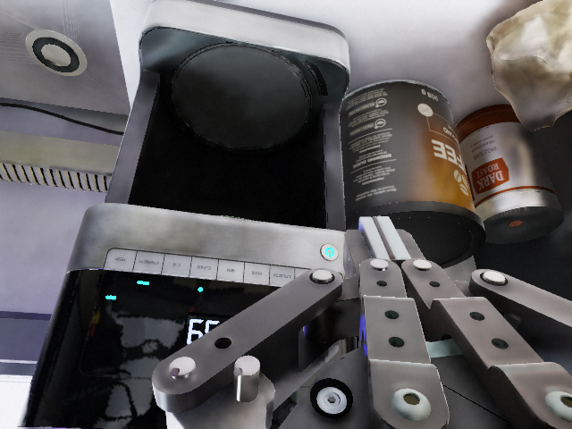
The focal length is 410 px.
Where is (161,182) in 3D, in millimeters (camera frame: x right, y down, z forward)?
(-127, -32, 413)

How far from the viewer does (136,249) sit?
0.802 feet

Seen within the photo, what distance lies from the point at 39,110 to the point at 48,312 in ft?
0.923

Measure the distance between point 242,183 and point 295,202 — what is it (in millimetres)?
76

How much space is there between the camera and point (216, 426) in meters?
0.081

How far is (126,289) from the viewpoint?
0.764 feet

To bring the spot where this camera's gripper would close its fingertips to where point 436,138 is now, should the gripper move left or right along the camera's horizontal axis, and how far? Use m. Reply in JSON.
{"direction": "right", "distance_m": 0.120}

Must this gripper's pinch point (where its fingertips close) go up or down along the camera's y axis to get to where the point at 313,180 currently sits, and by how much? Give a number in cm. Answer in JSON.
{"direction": "up", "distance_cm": 4.5}

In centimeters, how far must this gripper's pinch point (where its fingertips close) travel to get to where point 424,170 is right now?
25.2

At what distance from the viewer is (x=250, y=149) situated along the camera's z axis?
49.3 centimetres

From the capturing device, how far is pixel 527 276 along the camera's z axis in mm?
493

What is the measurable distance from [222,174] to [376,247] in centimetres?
36.2

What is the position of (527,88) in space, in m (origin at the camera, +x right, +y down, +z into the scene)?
(0.233, -0.122, 0.391)

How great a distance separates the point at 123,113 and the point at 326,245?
0.556 metres

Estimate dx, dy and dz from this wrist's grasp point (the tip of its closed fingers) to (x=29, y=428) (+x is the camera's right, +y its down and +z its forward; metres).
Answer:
(-0.160, 0.094, 0.031)

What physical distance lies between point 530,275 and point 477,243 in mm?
125

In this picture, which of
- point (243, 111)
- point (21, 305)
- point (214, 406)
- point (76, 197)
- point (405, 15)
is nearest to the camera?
point (214, 406)

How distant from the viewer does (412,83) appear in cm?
45.2

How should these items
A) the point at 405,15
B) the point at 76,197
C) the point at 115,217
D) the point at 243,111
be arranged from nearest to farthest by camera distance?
1. the point at 115,217
2. the point at 405,15
3. the point at 243,111
4. the point at 76,197

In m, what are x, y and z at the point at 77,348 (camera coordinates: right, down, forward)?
(-0.110, 0.070, 0.214)

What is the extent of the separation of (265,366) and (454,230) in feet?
1.148

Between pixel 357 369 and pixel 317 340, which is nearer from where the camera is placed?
pixel 357 369

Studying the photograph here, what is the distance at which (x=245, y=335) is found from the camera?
0.094 meters

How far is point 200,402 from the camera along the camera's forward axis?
0.267 feet

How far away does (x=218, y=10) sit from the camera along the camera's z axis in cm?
37.0

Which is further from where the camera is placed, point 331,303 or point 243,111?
point 243,111
